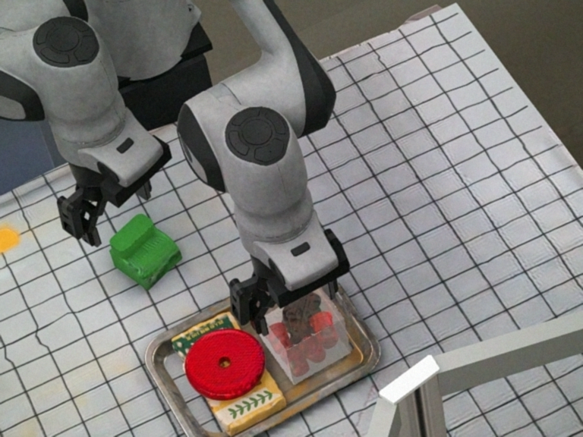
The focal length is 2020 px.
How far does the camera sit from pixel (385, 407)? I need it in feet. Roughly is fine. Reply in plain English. Looks like 5 ft.
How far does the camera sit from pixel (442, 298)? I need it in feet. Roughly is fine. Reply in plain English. Looks like 8 ft.
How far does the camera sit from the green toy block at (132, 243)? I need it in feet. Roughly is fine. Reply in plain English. Looks like 8 ft.
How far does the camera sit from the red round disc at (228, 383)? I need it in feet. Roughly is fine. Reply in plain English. Looks like 8 ft.
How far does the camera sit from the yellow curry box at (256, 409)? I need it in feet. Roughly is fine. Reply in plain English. Looks like 8 ft.
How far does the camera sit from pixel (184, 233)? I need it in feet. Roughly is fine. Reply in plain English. Looks like 8 ft.
